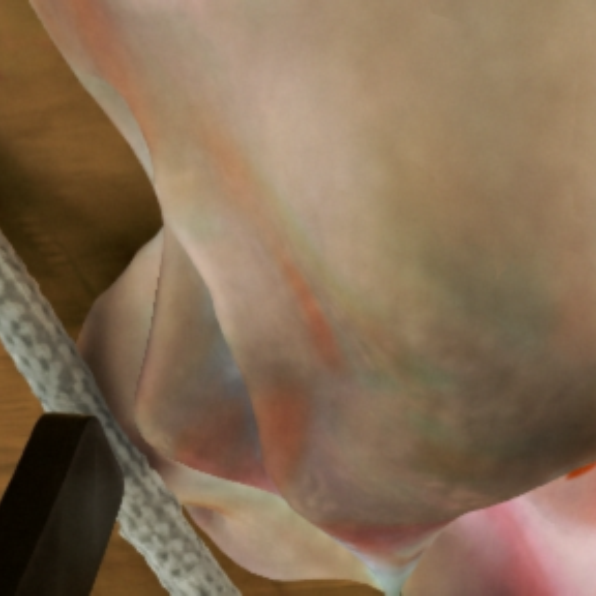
| point column 214, row 352 L/R of the fingertips | left |
